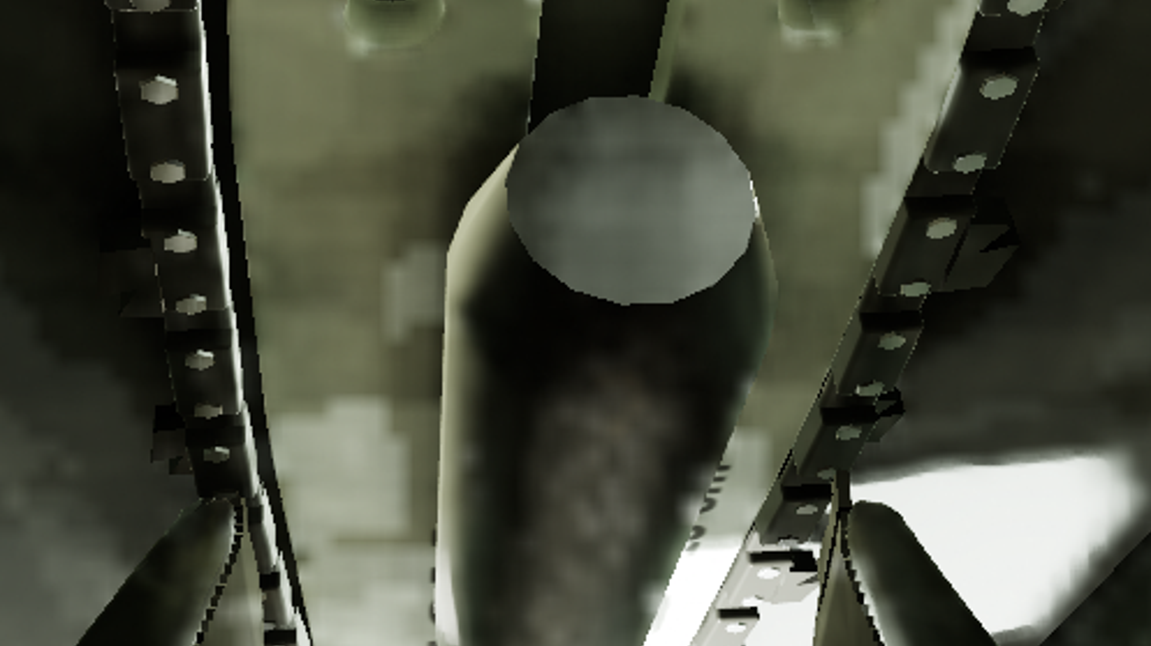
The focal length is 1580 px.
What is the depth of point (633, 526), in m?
0.080
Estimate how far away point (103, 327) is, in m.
0.098
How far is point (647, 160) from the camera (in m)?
0.071
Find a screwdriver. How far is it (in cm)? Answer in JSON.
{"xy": [584, 313], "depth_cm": 6.7}
